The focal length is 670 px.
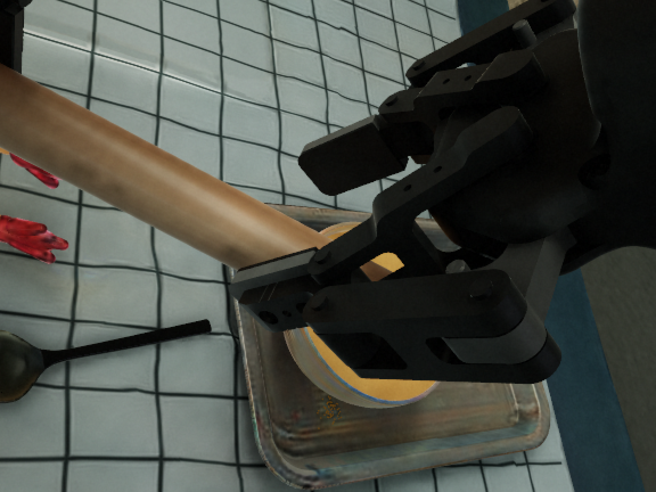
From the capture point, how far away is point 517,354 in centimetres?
13.9

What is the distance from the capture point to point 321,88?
21.68 inches

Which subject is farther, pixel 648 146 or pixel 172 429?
pixel 172 429

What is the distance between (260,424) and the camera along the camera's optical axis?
0.376 metres

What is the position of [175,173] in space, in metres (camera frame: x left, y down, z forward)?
(0.054, -0.026, 0.240)

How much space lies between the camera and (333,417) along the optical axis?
1.385 feet

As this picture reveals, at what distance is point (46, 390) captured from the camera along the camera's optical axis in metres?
0.339

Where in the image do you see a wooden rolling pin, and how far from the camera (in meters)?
(131, 164), 0.236 meters

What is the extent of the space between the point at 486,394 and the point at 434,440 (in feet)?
0.229

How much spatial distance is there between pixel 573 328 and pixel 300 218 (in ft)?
0.962

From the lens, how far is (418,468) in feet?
1.386

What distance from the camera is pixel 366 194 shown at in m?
0.529

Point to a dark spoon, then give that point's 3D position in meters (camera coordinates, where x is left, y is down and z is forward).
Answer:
(7, 359), at (0.159, 0.056, 0.334)

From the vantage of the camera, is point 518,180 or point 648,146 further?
point 518,180

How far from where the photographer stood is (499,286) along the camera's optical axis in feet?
0.444

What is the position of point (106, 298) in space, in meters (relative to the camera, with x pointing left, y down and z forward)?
(0.124, 0.030, 0.376)

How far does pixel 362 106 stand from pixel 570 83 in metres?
0.404

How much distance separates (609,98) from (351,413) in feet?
1.077
